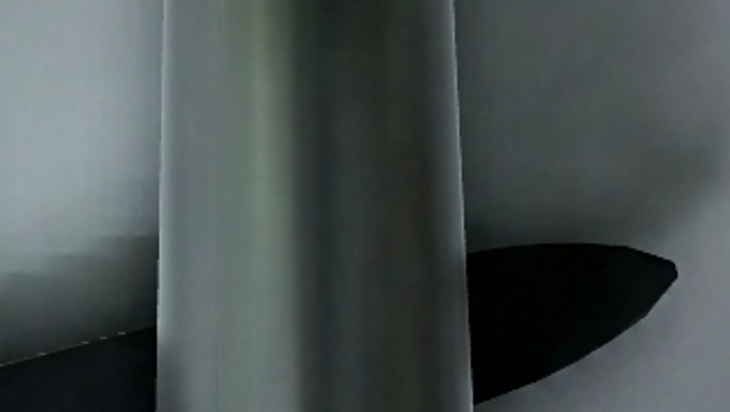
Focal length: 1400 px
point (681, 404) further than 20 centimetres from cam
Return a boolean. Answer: false
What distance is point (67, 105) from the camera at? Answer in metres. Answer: Roughly 0.143 metres.
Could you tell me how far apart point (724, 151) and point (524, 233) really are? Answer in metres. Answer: I'd say 0.026 metres.
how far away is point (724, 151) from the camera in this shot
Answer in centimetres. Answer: 16.1 centimetres, roughly.
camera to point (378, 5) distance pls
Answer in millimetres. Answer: The camera is 122 millimetres from point (378, 5).
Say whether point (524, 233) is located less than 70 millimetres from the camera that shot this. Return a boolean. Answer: false
